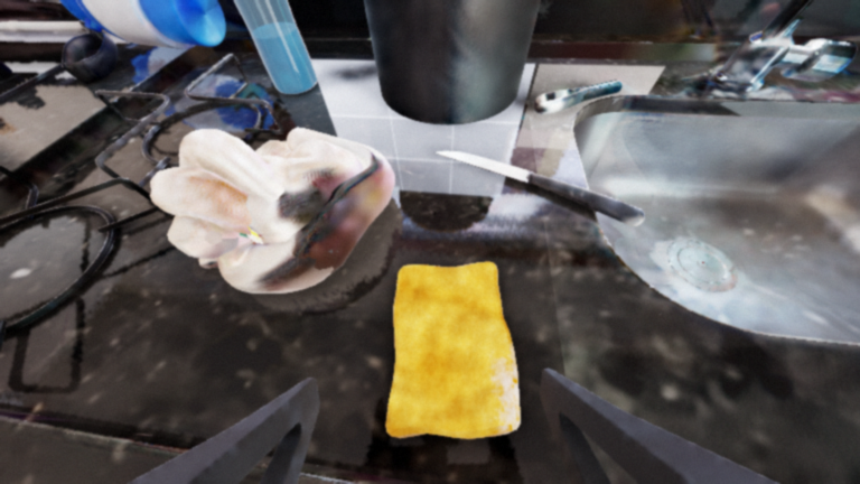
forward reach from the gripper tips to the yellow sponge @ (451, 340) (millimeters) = 54
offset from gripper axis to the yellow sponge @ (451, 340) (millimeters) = 14 right, then 17 down
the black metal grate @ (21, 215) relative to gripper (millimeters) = 303 left, then 52 up, then 112 forward
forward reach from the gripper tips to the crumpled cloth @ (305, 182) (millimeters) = 85
